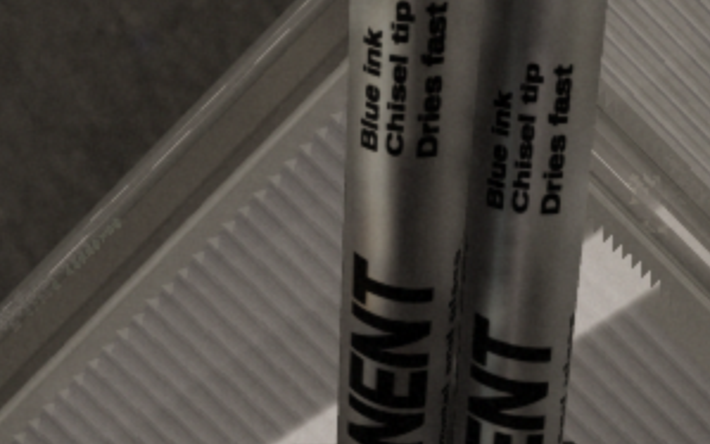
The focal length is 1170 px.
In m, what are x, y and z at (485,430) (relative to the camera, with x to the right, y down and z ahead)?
(0.014, 0.023, 0.129)

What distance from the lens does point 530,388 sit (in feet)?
0.415

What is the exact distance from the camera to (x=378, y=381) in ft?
0.414

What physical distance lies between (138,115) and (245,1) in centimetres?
2.3

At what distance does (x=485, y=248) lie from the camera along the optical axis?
0.123 m

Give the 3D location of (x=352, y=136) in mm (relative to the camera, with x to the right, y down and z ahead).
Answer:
(0, -8, 115)

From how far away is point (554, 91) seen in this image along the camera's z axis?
11.5 centimetres

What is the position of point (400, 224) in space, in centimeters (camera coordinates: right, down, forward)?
(0.4, 0.0, 11.6)

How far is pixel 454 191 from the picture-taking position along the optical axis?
116 millimetres

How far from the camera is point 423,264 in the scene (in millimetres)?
118

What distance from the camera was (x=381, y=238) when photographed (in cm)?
11.7

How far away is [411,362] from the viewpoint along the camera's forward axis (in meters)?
0.124

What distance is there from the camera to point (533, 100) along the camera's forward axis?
115 mm
